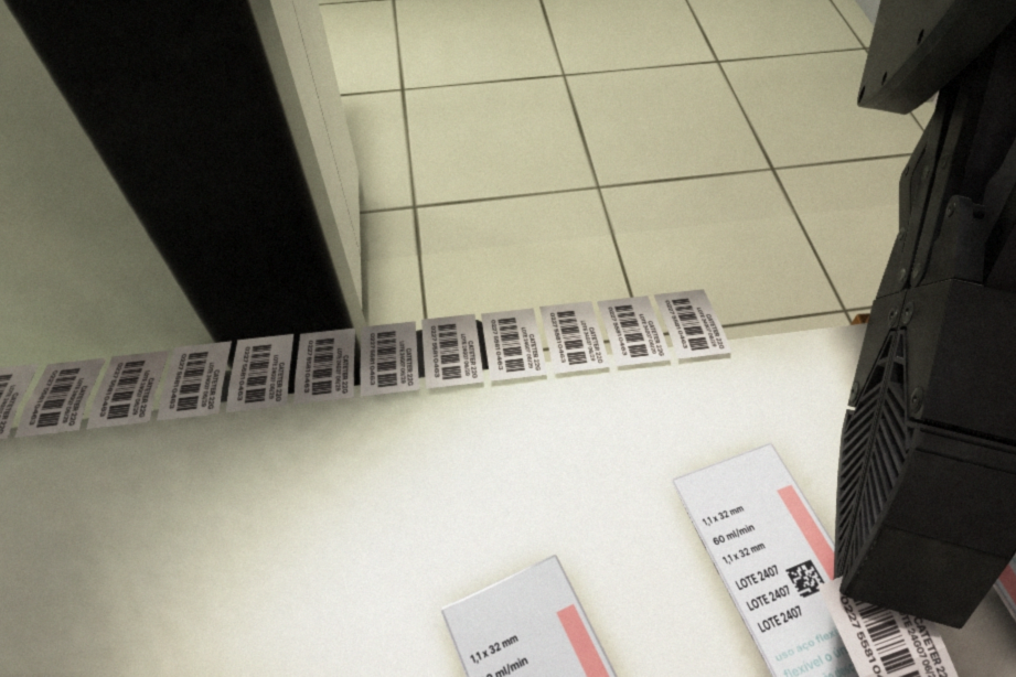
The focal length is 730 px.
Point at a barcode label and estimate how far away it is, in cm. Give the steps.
Pixel: (632, 331)
Opposite edges: (608, 338), (658, 323)
Size in the image = √((658 - 608)² + (338 - 323)²) = 52 px
True size ≈ 2.1 cm
Depth = focal length · true size / size in the image = 730 · 2.1 / 52 = 29.5 cm
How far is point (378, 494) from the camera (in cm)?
23.5
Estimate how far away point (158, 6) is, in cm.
49.0
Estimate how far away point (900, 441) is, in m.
0.155
